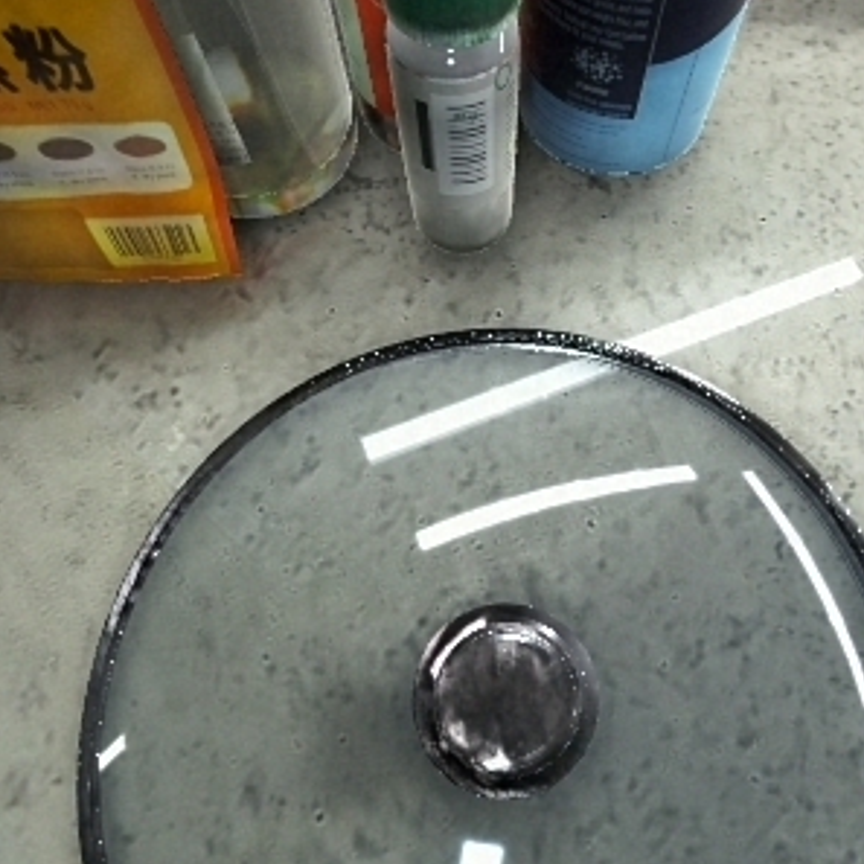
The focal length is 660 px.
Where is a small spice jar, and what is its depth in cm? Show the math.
Pixel: (455, 120)
Opposite edges: (398, 135), (514, 135)
Apparent size = 514 − 398 = 116 px
Physical size ≈ 3.9 cm
Distance = focal length × physical size / apparent size = 660 × 3.9 / 116 = 22.2 cm
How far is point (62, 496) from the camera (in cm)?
24.0
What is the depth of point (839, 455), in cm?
24.4
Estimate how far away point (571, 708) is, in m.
0.168
